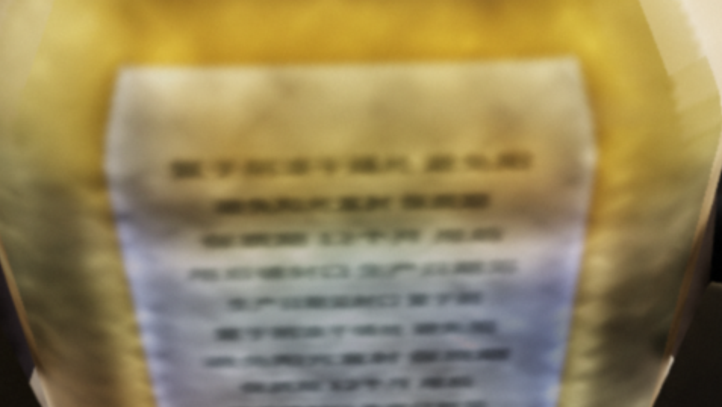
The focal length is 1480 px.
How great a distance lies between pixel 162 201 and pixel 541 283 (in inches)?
1.19

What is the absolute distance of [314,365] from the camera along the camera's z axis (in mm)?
124

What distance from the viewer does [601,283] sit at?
11.6 cm

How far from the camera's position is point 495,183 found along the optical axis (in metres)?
0.106

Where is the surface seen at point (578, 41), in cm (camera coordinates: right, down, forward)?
(1.5, -1.1, 10.0)

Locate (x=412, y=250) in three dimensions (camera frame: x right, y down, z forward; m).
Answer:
(0.004, 0.004, 0.112)

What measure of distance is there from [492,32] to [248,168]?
0.064 feet

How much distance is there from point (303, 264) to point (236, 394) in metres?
0.020

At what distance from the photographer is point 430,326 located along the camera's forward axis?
12.0 centimetres

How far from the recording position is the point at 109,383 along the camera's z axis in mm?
127

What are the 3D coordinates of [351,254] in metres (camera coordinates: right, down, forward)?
(-0.001, 0.004, 0.112)

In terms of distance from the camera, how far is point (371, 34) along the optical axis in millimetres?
99

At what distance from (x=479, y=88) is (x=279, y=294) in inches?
1.01

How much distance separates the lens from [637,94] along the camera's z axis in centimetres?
10.2

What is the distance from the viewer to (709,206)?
117 millimetres

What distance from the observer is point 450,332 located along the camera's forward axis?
121 mm
